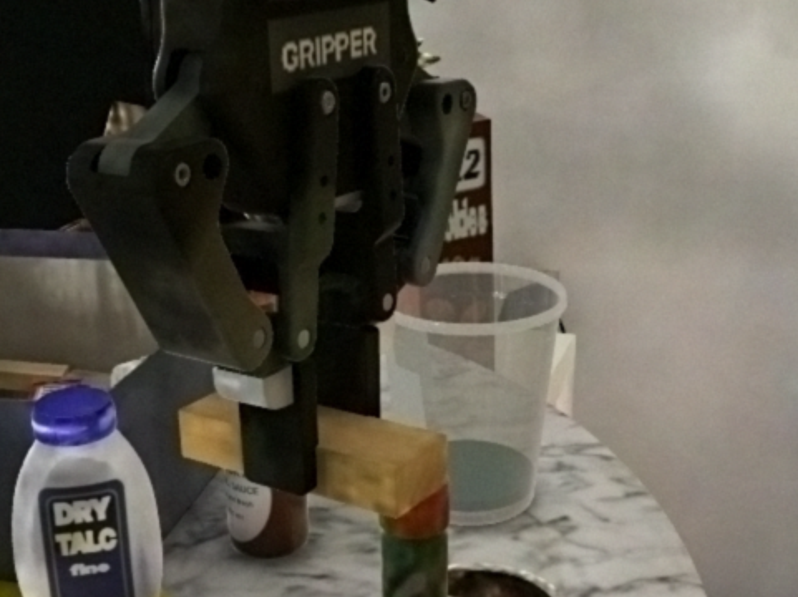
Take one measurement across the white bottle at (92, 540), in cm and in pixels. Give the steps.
True size ≈ 7.3 cm
Edges: (13, 551), (160, 532)
Size in the image = √((160 − 13)² + (551 − 532)²) = 148 px
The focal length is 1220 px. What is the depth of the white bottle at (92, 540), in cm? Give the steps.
Depth = focal length × true size / size in the image = 1220 × 7.3 / 148 = 60.2 cm
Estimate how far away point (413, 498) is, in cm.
31.7
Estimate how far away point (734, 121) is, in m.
1.422
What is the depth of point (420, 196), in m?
0.342
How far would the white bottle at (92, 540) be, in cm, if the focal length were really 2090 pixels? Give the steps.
Depth = focal length × true size / size in the image = 2090 × 7.3 / 148 = 103.1 cm
